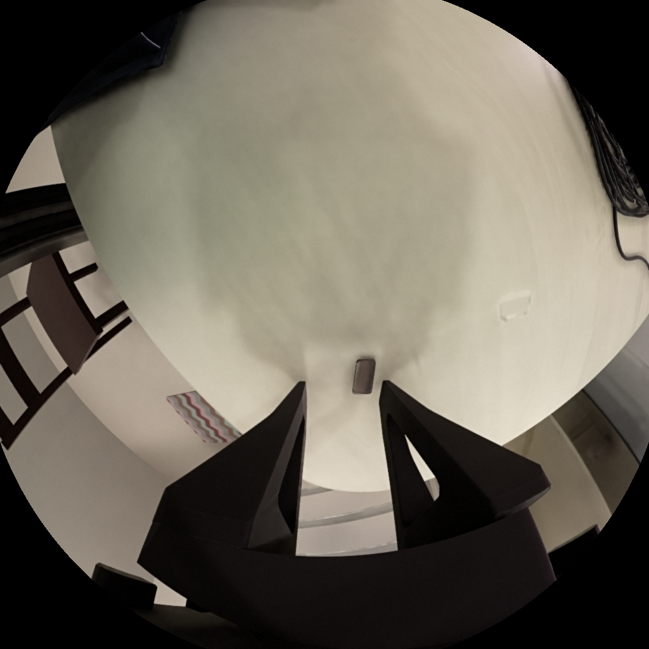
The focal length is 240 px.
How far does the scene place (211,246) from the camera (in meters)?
0.080

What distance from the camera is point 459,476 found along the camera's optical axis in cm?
3.7

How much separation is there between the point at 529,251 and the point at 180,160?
15.1 cm

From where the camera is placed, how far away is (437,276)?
0.084 meters

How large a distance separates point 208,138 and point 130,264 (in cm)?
6.6

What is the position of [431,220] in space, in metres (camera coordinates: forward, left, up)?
(0.075, -0.039, 0.038)

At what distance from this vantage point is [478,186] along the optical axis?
6.7 centimetres

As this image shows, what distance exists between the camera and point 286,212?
7.5 centimetres

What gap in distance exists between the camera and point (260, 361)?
0.104 meters

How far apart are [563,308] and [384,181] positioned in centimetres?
12.5

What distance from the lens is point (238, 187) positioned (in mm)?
70

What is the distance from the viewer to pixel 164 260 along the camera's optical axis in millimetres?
82

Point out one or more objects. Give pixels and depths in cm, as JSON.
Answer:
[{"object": "small brown block", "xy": [366, 383], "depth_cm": 10.6}]

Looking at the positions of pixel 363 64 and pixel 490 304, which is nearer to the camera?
pixel 363 64

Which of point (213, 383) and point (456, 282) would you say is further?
point (213, 383)

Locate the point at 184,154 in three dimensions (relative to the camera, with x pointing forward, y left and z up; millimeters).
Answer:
(63, 53, 64)
